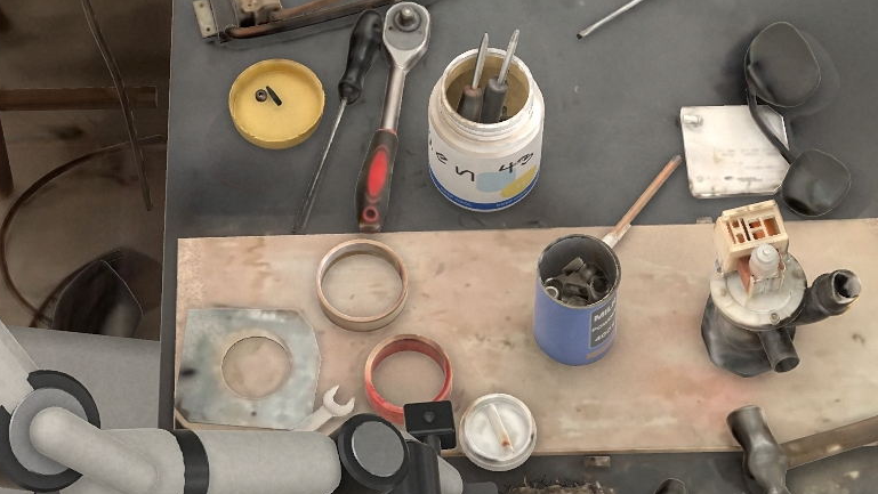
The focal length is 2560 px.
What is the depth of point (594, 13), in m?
2.50
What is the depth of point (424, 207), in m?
2.41
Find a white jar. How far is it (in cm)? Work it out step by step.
Location: (512, 158)
Opposite edges: (428, 125), (542, 135)
Span in pixels = √((542 - 428)² + (135 - 125)²) = 114 px
True span ≈ 10.3 cm
Distance = focal length · true span / span in pixels = 2560 · 10.3 / 114 = 231.3 cm
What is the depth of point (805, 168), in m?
2.37
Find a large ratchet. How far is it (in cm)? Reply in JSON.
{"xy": [377, 175], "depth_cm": 238.9}
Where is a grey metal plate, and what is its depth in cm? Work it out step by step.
Location: (195, 382)
Opposite edges: (180, 361), (319, 372)
Span in pixels = √((319 - 180)² + (372 - 361)²) = 139 px
True span ≈ 12.7 cm
Distance = focal length · true span / span in pixels = 2560 · 12.7 / 139 = 233.9 cm
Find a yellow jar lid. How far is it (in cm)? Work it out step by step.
Location: (301, 104)
Opposite edges: (228, 104), (324, 104)
Span in pixels = 324 - 228 = 96 px
True span ≈ 9.2 cm
Distance = focal length · true span / span in pixels = 2560 · 9.2 / 96 = 245.3 cm
